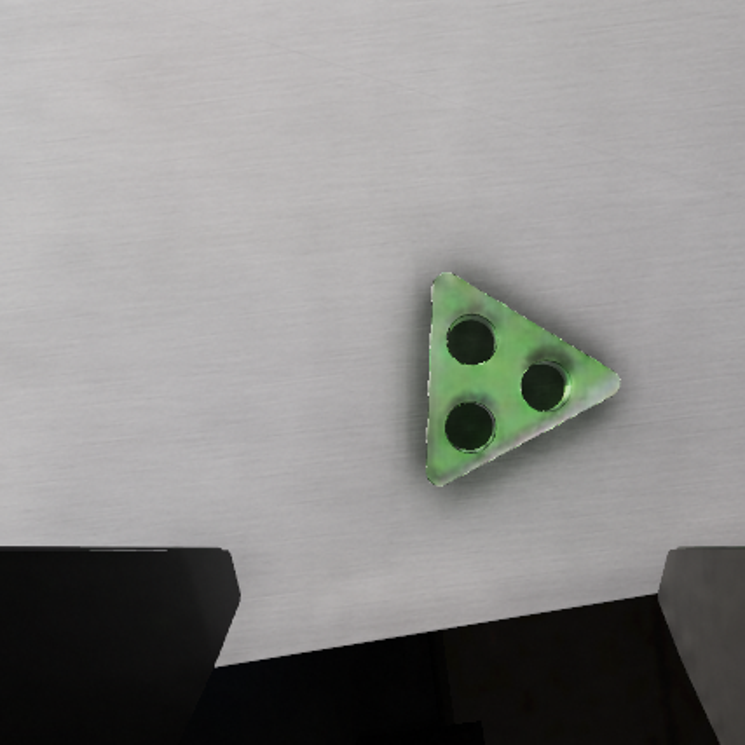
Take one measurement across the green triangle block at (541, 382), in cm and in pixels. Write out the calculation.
Physical size: about 4.7 cm
Endpoints: (429, 378), (619, 385)
Size in pixels = sqrt((619 - 429)^2 + (385 - 378)^2) = 190 px
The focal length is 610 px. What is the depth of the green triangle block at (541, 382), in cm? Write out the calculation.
Depth = focal length * physical size / size in pixels = 610 * 4.7 / 190 = 15.1 cm
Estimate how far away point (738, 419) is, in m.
0.16
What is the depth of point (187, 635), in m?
0.09
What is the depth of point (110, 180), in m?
0.16
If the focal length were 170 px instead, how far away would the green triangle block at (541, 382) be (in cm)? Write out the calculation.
Depth = focal length * physical size / size in pixels = 170 * 4.7 / 190 = 4.2 cm
